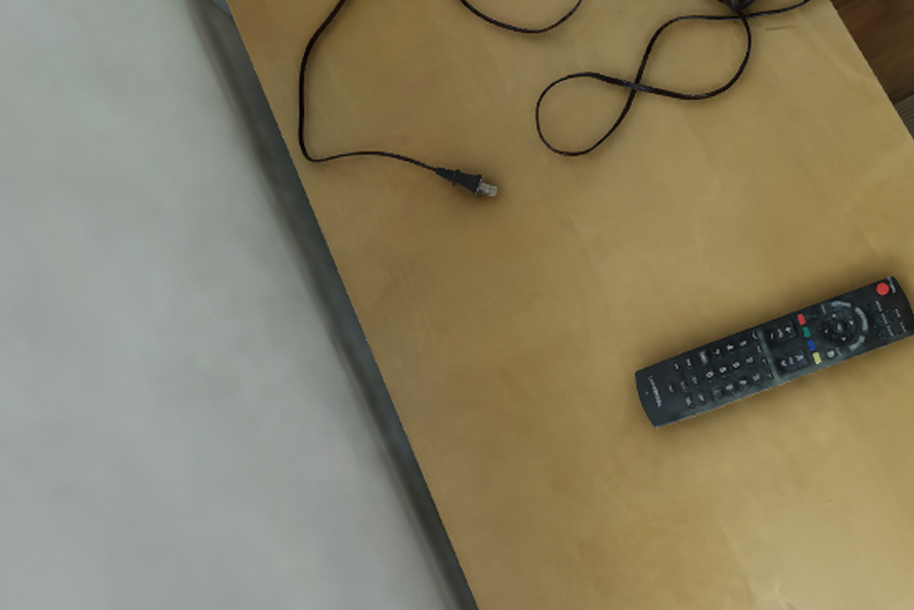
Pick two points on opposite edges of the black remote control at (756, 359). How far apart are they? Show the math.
True size ≈ 21.2 cm
Edges: (641, 402), (908, 303)
Size in the image = √((908 − 641)² + (402 − 303)²) = 285 px
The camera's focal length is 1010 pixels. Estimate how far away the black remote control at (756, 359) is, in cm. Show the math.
Depth = focal length × true size / size in the image = 1010 × 21.2 / 285 = 75.1 cm
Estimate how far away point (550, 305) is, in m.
0.861
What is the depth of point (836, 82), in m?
0.815
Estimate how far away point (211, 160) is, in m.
0.887
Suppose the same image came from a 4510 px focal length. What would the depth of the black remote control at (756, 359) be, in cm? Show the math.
Depth = focal length × true size / size in the image = 4510 × 21.2 / 285 = 335.5 cm
